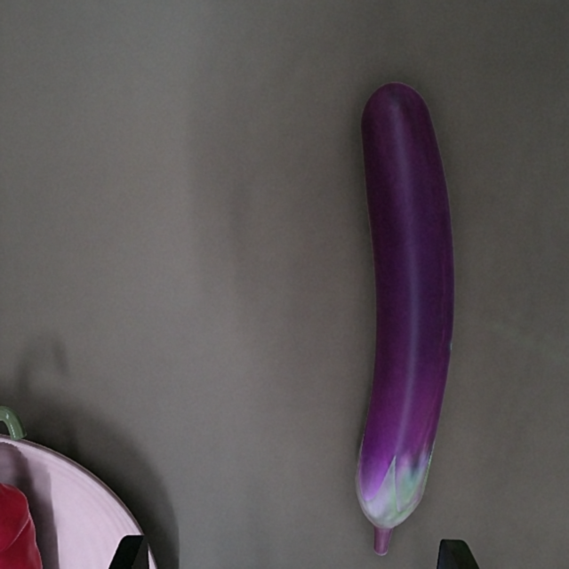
Please give distance of point (x=527, y=400) from the purple eggplant at (x=396, y=404).
(a) 20.8 cm (b) 45.6 cm (c) 4.3 cm (d) 9.5 cm
d
Compute the depth of the purple eggplant at (x=396, y=404) in camera coordinates.
(a) 14.8 cm (b) 9.0 cm (c) 24.3 cm (d) 40.1 cm
c
How far from the camera would you say point (x=210, y=399) is?
(a) 91.9 cm (b) 15.3 cm (c) 27.8 cm (d) 50.5 cm
c
depth of point (x=527, y=400)
(a) 116.7 cm (b) 28.5 cm (c) 57.6 cm (d) 14.0 cm
b
how far away is point (x=482, y=133) from the camera in this shot
(a) 74.5 cm (b) 52.3 cm (c) 36.7 cm (d) 25.8 cm
d
In the actual world, point (x=210, y=399) is how far from point (x=92, y=101)?
(a) 24.8 cm (b) 36.4 cm (c) 16.9 cm
c
So which is further, point (x=92, y=101) or point (x=491, y=469)?
(a) point (x=491, y=469) (b) point (x=92, y=101)
a
